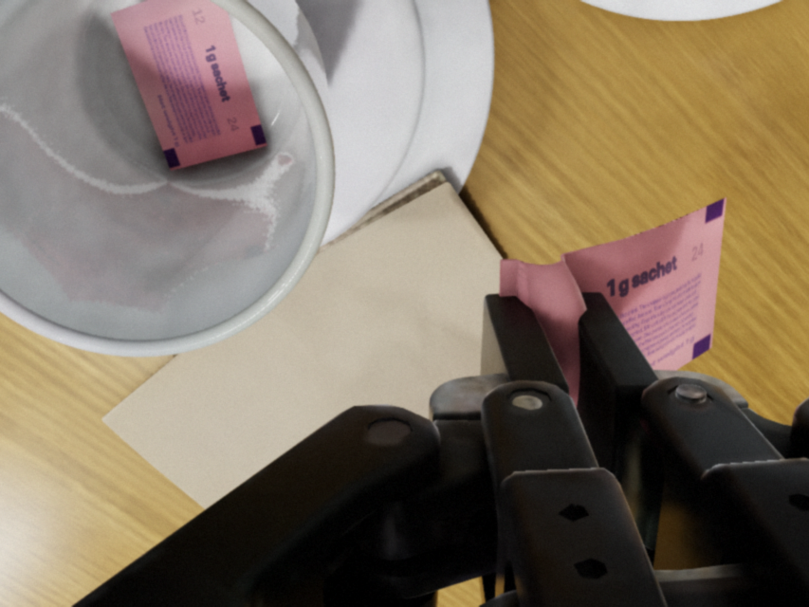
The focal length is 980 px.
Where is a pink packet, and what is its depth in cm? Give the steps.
Position in the image: (177, 42)
Opposite edges: (140, 93), (242, 62)
Apparent span = √((242 − 140)² + (93 − 62)²) = 107 px
Real span ≈ 3.4 cm
Depth = focal length × real span ÷ apparent span = 980 × 3.4 ÷ 107 = 31.1 cm
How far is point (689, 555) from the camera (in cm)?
11.3
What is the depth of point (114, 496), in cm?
39.4
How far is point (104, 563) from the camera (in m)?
0.41
